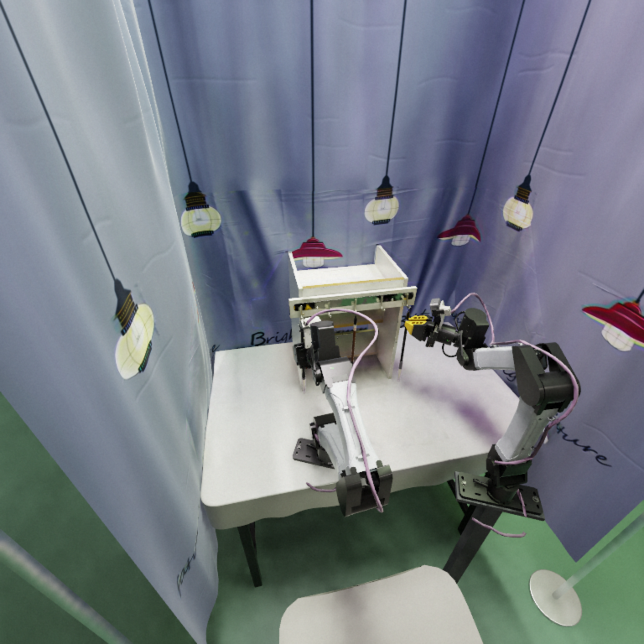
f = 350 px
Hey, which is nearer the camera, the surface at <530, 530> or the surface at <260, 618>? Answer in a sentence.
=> The surface at <260, 618> is in front.
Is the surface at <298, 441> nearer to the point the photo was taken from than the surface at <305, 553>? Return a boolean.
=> true
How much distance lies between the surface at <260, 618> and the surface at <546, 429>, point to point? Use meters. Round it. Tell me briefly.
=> roughly 1.2 metres
